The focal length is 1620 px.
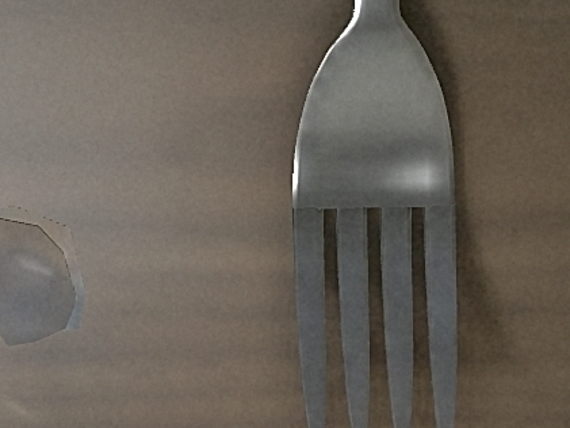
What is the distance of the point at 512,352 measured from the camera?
0.855ft

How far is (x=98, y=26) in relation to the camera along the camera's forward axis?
244mm

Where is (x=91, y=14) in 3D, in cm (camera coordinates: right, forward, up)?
(-2.9, 24.4, 3.0)

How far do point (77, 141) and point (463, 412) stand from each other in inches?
2.99

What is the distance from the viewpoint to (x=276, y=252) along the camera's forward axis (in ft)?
0.836

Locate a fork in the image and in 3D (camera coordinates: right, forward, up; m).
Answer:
[373, 144], at (0.013, 0.248, 0.011)

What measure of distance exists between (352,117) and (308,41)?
0.044ft

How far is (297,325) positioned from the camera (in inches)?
10.16

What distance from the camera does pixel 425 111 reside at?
0.806 feet

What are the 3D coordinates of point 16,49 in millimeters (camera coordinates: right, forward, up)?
(-41, 245, 25)

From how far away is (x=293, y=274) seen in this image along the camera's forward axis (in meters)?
0.256

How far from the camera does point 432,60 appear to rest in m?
0.248

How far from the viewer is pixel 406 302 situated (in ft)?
0.815
